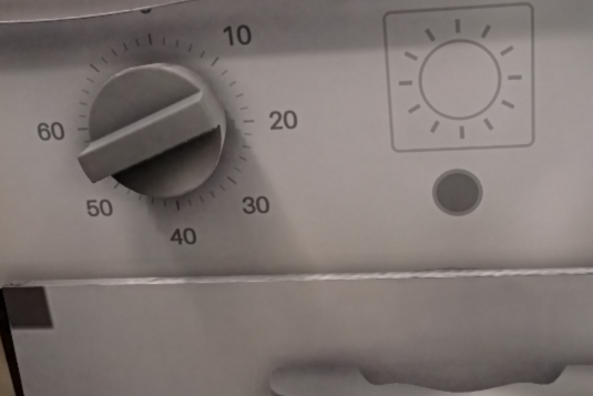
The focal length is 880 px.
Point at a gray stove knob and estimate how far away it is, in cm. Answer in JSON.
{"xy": [164, 151], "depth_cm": 26.7}
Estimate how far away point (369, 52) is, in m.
0.263
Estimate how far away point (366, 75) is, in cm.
26.6
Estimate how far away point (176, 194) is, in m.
0.272
